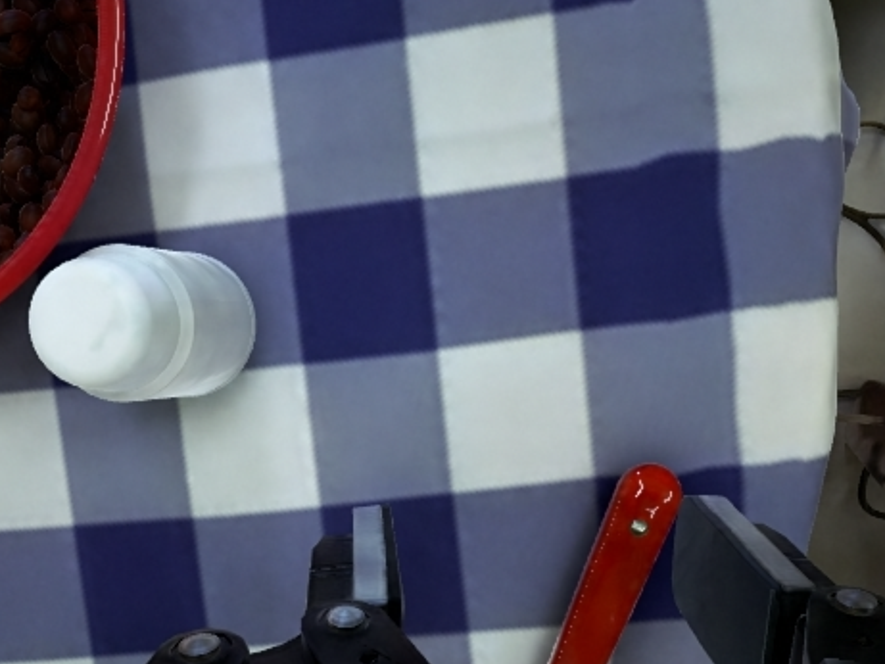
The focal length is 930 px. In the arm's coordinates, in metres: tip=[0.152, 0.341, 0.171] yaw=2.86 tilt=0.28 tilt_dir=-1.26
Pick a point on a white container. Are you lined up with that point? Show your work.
White container: pixel (139, 313)
Spot straight below the gripper: (522, 461)
Offset right in the image ≈ -0.087 m
Offset up in the image ≈ 0.045 m
Image right, in the arm's axes = (cos(yaw), sin(yaw)) = (cos(2.86), sin(2.86)) = (-0.961, 0.278)
Image up, in the arm's axes = (-sin(yaw), cos(yaw)) = (-0.278, -0.961)
Move = offset right * image right + offset up * image up = -0.087 * (-0.961, 0.278) + 0.045 * (-0.278, -0.961) = (0.071, -0.067) m
New position = tip + move = (0.152, 0.341) + (0.071, -0.067) = (0.223, 0.274) m
Length of the move = sqrt(0.071^2 + (-0.067)^2) = 0.098 m
Lined up (within 0.02 m)? 0.098 >= 0.02, so no
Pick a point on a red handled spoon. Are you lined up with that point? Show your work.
Red handled spoon: pixel (622, 530)
Spot straight below the gripper: (522, 461)
Offset right in the image ≈ 0.027 m
Offset up in the image ≈ -0.018 m
Image right, in the arm's axes = (cos(yaw), sin(yaw)) = (cos(2.86), sin(2.86)) = (-0.961, 0.278)
Image up, in the arm's axes = (-sin(yaw), cos(yaw)) = (-0.278, -0.961)
Move = offset right * image right + offset up * image up = 0.027 * (-0.961, 0.278) + (-0.018) * (-0.278, -0.961) = (-0.021, 0.025) m
New position = tip + move = (0.152, 0.341) + (-0.021, 0.025) = (0.131, 0.366) m
Length of the move = sqrt((-0.021)^2 + 0.025^2) = 0.033 m
Lined up (within 0.02 m)? 0.033 >= 0.02, so no
